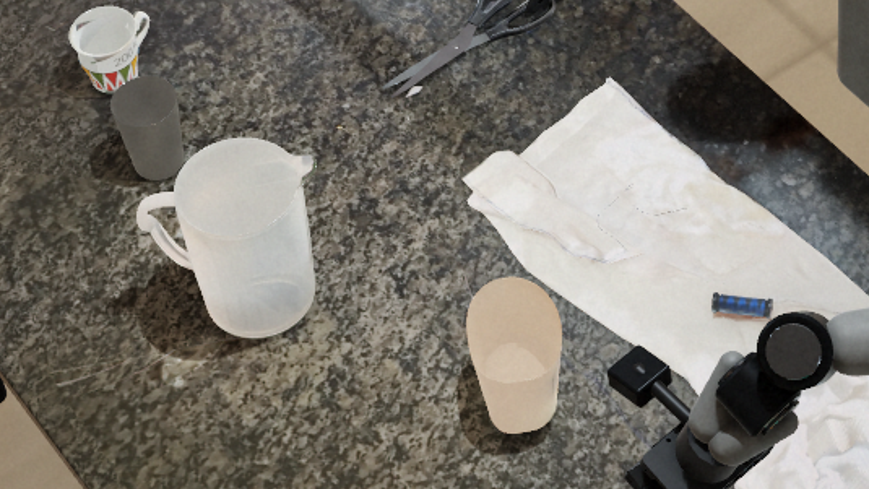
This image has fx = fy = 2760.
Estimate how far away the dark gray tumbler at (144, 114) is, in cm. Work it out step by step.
Physical span ~ 11.4 cm
Opposite edges: (140, 76), (153, 180)
Apparent span = sqrt((153 - 140)**2 + (180 - 76)**2) = 105 px
Depth = focal length * physical span / apparent span = 2760 * 11.4 / 105 = 299.7 cm
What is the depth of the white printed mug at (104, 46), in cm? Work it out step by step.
Physical span ~ 9.0 cm
Opposite edges: (95, 86), (114, 6)
Apparent span = sqrt((114 - 95)**2 + (86 - 6)**2) = 82 px
Depth = focal length * physical span / apparent span = 2760 * 9.0 / 82 = 302.9 cm
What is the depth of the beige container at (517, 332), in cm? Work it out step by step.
Physical span ~ 14.6 cm
Opposite edges: (505, 277), (530, 430)
Apparent span = sqrt((530 - 505)**2 + (430 - 277)**2) = 155 px
Depth = focal length * physical span / apparent span = 2760 * 14.6 / 155 = 260.0 cm
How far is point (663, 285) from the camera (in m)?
2.751
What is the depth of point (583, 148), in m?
2.883
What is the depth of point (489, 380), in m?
2.586
